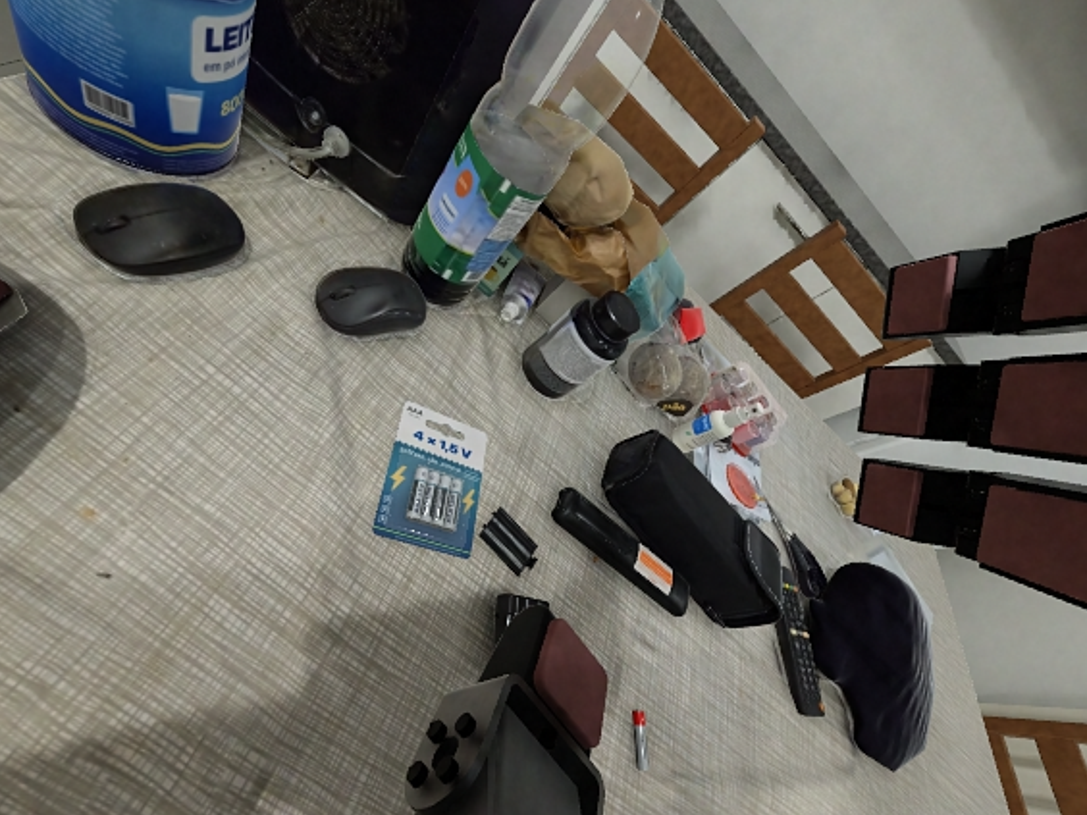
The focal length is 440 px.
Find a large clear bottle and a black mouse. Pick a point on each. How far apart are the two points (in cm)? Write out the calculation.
Large clear bottle: pixel (519, 164), depth ~ 32.0 cm
Black mouse: pixel (157, 218), depth ~ 30.5 cm
Gap across the image ~ 25.4 cm
Depth gap = 32.0 - 30.5 = 1.5 cm
Distance = sqrt(gap across the image**2 + depth gap**2) = sqrt(25.4**2 + 1.5**2) = 25.4 cm
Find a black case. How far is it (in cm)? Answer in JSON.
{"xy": [748, 573], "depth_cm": 46.0}
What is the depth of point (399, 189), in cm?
42.8
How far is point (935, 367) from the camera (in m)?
0.151
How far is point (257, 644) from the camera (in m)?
0.273
